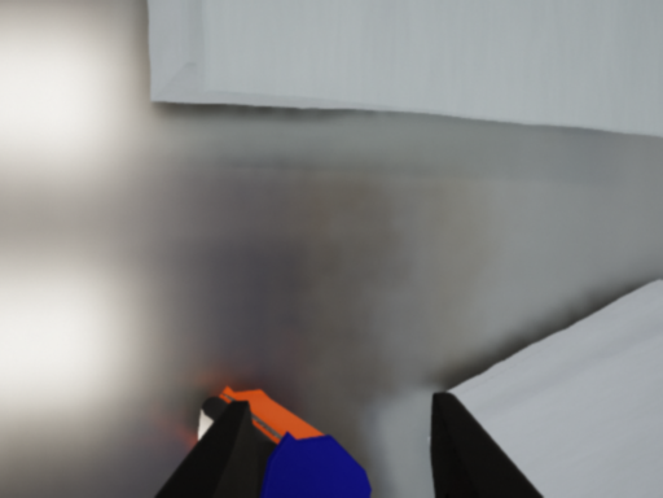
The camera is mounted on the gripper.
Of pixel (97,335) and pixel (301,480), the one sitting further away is pixel (97,335).
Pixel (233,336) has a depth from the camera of 27 centimeters.
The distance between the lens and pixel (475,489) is 8 centimeters.
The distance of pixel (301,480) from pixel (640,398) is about 19 centimeters.
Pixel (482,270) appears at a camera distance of 32 centimeters.
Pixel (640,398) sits 31 centimeters from the camera.
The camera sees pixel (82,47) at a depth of 25 centimeters.
